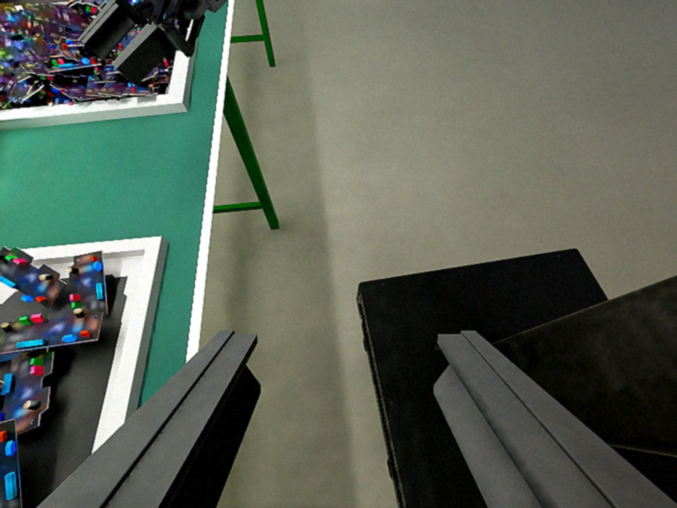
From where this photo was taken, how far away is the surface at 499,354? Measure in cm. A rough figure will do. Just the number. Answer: 8
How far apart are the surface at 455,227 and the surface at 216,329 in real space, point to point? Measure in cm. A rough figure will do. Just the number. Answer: 110
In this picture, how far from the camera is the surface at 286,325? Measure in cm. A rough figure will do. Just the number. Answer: 111
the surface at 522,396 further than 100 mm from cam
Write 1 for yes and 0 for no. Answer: 0
